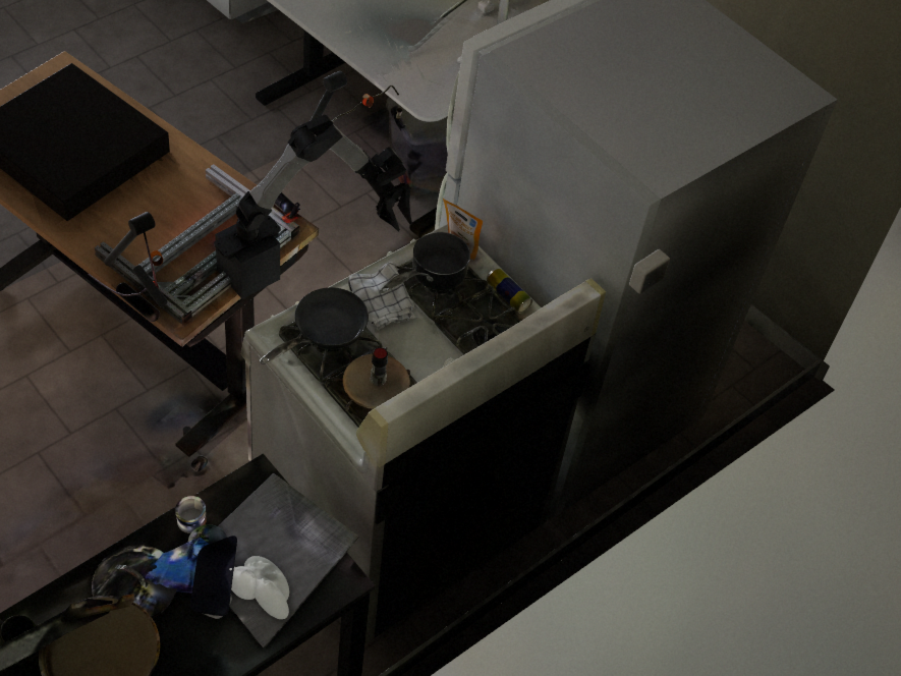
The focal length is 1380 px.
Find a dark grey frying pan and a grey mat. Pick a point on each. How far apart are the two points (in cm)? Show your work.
Dark grey frying pan: pixel (331, 310), depth ≈ 392.4 cm
Grey mat: pixel (267, 533), depth ≈ 367.5 cm
Gap in the image plane ≈ 61.2 cm
Depth gap = 392.4 - 367.5 = 24.9 cm
Total distance = √(gap in the image plane² + depth gap²) = √(61.2² + 24.9²) = 66.1 cm
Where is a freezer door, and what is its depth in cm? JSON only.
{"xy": [472, 57], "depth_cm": 380.1}
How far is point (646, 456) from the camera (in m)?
4.803
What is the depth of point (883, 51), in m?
4.155
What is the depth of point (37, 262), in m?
5.049
